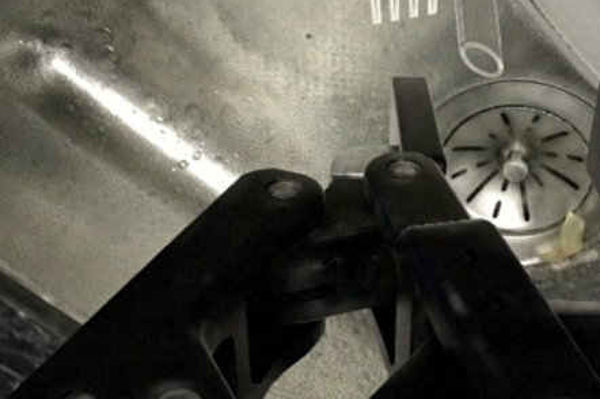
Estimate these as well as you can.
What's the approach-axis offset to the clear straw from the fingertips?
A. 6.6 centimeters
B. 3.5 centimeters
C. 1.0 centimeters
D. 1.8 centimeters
B.
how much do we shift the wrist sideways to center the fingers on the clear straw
Left: 0.2 centimeters.
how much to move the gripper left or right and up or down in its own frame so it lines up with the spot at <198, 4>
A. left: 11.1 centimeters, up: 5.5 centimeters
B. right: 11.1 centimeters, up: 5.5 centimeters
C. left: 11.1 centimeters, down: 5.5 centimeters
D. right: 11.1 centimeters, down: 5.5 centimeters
C.
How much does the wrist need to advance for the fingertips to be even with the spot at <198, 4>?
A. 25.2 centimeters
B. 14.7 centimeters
A.
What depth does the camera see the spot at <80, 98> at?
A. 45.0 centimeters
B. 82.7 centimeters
A.
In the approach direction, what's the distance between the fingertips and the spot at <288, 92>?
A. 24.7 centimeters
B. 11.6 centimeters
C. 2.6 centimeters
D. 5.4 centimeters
A.
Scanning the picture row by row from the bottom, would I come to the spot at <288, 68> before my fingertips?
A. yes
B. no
B.
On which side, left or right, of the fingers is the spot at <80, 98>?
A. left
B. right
A.
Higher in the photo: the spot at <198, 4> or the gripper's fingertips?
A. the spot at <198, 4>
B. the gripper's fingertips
A.
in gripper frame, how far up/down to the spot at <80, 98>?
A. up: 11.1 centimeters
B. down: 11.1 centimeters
B.
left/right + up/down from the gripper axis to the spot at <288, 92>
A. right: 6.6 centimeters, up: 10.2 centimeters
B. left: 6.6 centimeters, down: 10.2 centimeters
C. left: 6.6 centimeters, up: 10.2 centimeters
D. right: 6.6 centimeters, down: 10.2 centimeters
B.
